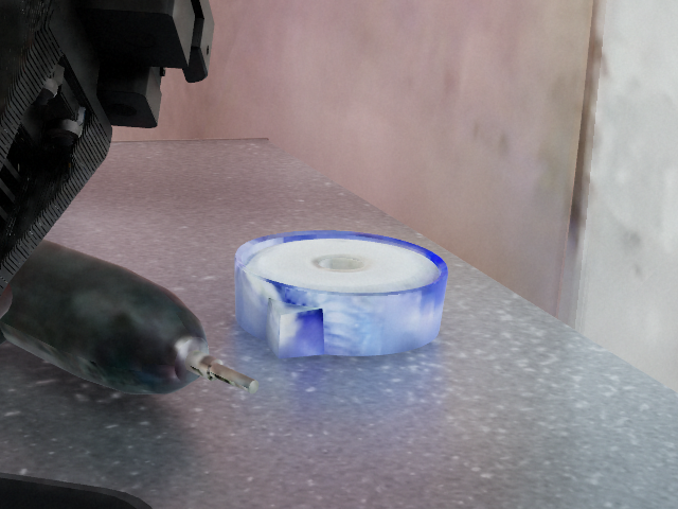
camera-to-pixel x=320, y=337 minus camera-to-pixel x=105, y=340?
[A] 699 millimeters [B] 154 millimeters [C] 328 millimeters [D] 72 millimeters

D

The tape roll near x=344, y=274 is how far from the camera?
[A] 1161 millimeters [B] 530 millimeters

B

distance from camera to pixel x=442, y=279?
[A] 1089 millimeters [B] 529 millimeters [C] 257 millimeters

B

What's the depth of pixel x=331, y=257 in this frame?
[A] 555 millimeters [B] 1122 millimeters

A

Along the camera's depth axis, how much farther is pixel x=278, y=304 than pixel x=92, y=40?
[A] 39 millimeters [B] 71 millimeters [C] 242 millimeters [D] 131 millimeters

C

Taking depth into account, what's the distance between the tape roll near x=344, y=274 and pixel x=331, y=257?
[A] 6 millimeters [B] 27 millimeters [C] 3 millimeters [D] 13 millimeters

B

I want to know how far pixel x=96, y=116 is from the camera.
[A] 274 millimeters [B] 68 millimeters [C] 137 millimeters

A

